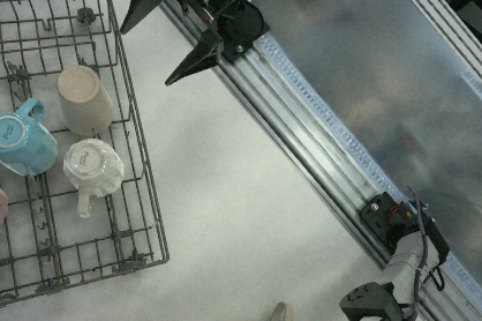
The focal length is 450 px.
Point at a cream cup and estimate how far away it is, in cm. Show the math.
Pixel: (97, 180)
Edges: (71, 183), (123, 166)
Span in the image = sqrt((123 - 71)^2 + (183 - 166)^2) = 55 px
Real span ≈ 8.5 cm
Distance from the camera = focal length * real span / span in the image = 450 * 8.5 / 55 = 69.5 cm
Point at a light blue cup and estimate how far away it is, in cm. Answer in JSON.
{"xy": [28, 146], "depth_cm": 65.1}
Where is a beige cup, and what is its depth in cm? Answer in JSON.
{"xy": [87, 95], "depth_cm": 66.9}
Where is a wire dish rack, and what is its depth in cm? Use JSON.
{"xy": [89, 17], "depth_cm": 84.3}
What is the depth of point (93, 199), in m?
0.74
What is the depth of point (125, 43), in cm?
89.2
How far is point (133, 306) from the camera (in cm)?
78.1
